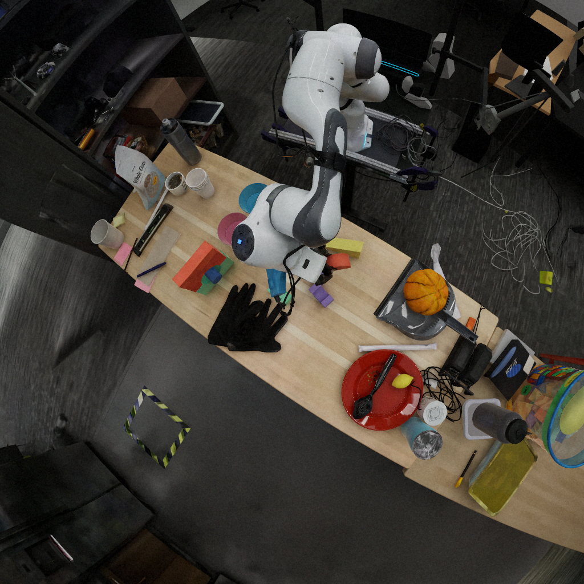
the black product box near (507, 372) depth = 76cm
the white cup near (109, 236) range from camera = 99cm
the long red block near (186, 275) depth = 81cm
